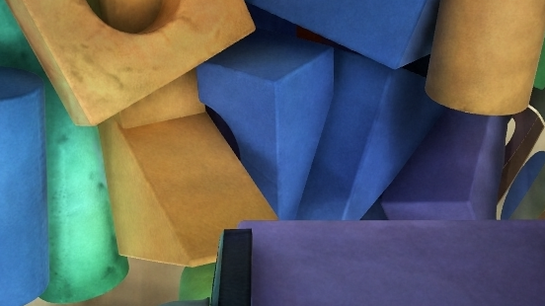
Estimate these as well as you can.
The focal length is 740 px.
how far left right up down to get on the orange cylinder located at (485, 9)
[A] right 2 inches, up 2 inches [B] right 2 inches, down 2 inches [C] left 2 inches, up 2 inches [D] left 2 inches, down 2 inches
[A]
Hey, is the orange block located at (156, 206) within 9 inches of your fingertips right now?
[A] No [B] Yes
[B]
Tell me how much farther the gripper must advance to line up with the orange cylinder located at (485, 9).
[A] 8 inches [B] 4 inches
[B]
